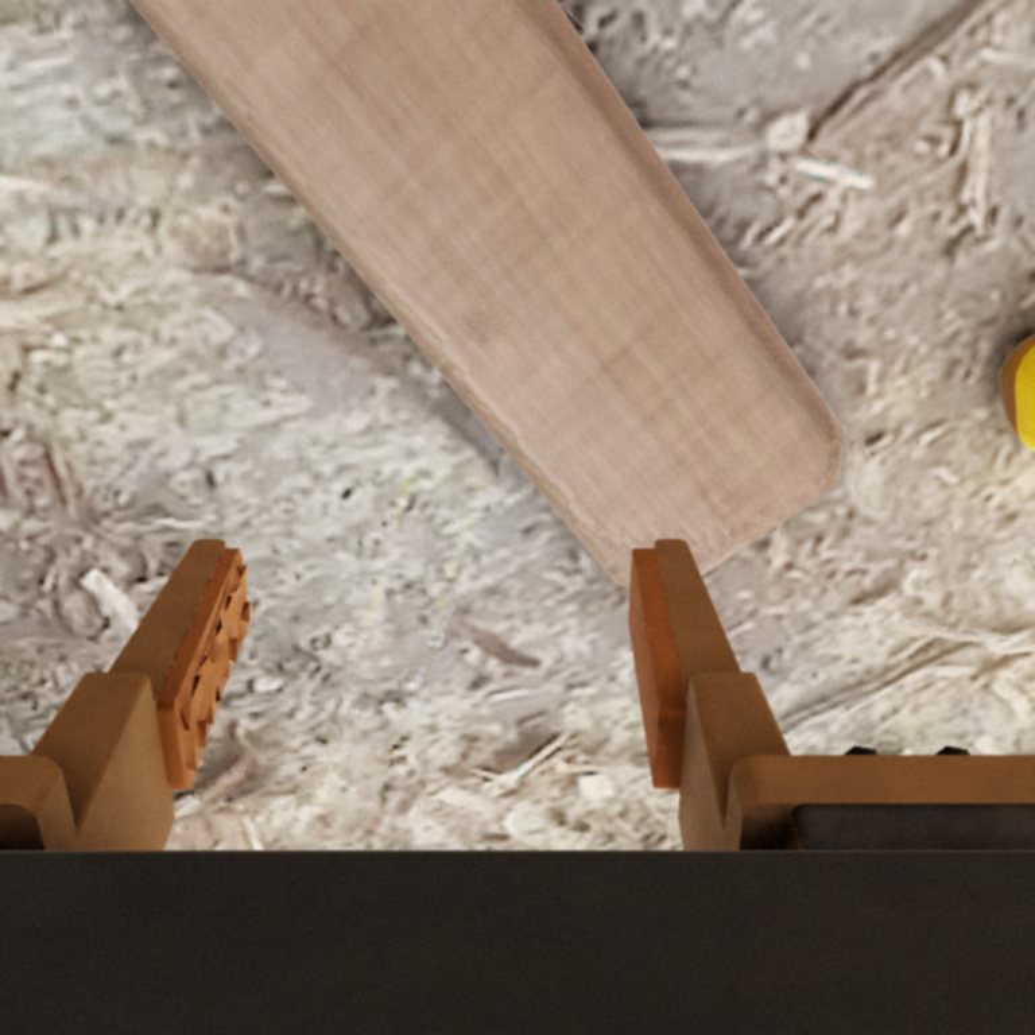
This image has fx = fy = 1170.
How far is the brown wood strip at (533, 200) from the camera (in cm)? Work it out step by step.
Actual size ≈ 4.7 cm
Opposite edges: (393, 317), (633, 117)
Size in pixels = √((633 − 393)² + (317 − 117)²) = 312 px
Distance = focal length × actual size / size in pixels = 1170 × 4.7 / 312 = 17.6 cm
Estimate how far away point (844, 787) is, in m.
0.10
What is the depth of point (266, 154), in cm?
17.0
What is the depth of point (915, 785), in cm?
9.7
